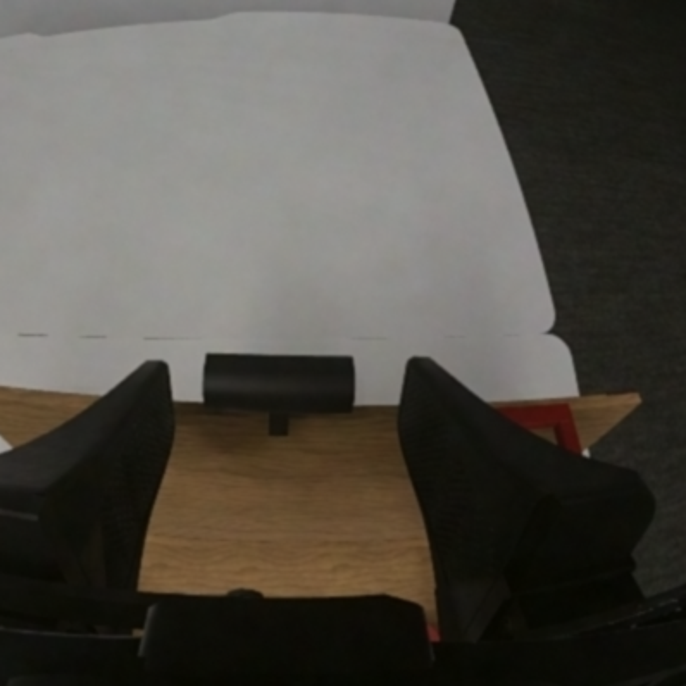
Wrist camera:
[request] Give the depth of pixel (190,276) relative to the camera. (Unit: inches) Digits only.
[reply] 19.8
[request] How far off is pixel (307,517) from whoever took this picture (inches)? Digits only.
[reply] 9.6
[request] Pixel (197,281): less than 30 in from camera? Write 1 for yes and 0 for no.
[reply] 1
[request] Tell me the distance between the camera and pixel (280,45). (Unit: inches) Digits only.
[reply] 26.0
